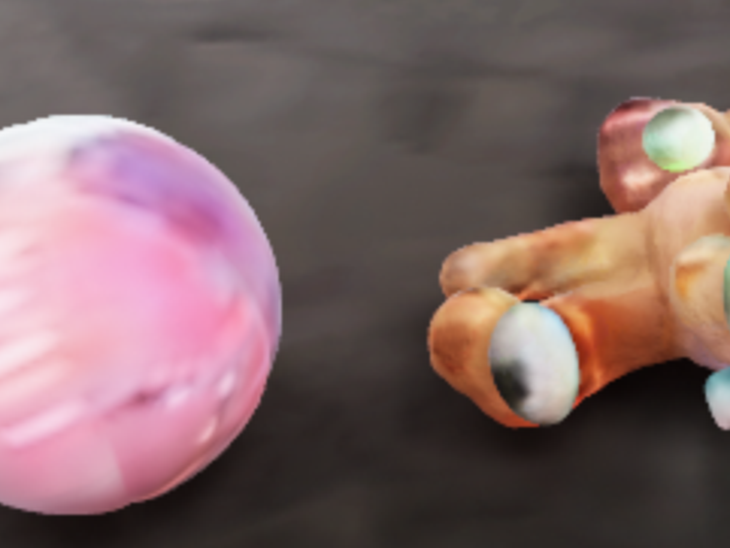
Prompt: Check: the multicoloured ball located at (x=86, y=274) nearer than 30in to camera? (yes/no)
Response: yes

Prompt: Can you tell how far the surface at (x=358, y=516) is from the camera?
Response: 18.5in

Prompt: Need the farther of the surface at (x=116, y=28) and the surface at (x=98, y=461) from the camera.
Response: the surface at (x=116, y=28)

Prompt: which is nearer, the surface at (x=719, y=395) or the surface at (x=213, y=155)
Response: the surface at (x=719, y=395)

